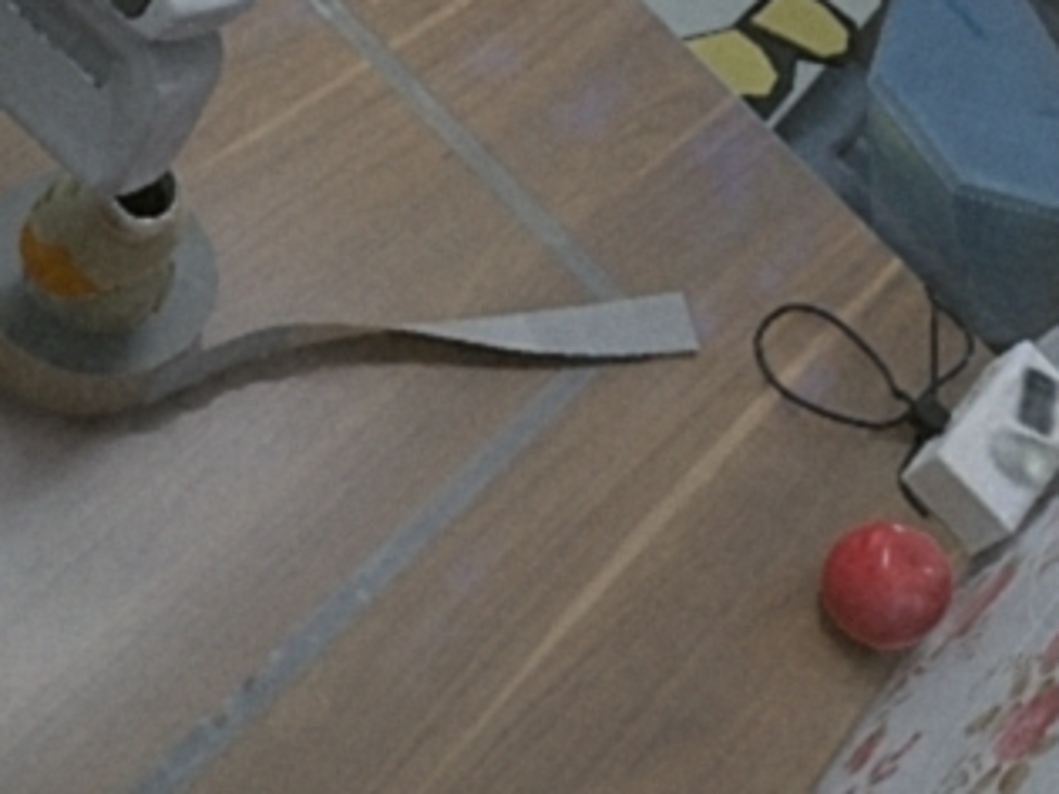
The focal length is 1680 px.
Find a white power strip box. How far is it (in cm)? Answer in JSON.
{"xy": [986, 428], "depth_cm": 111.8}
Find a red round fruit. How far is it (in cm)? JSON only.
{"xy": [892, 610], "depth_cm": 99.8}
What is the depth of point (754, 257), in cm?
117.0
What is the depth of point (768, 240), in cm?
118.3
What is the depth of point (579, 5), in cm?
121.6
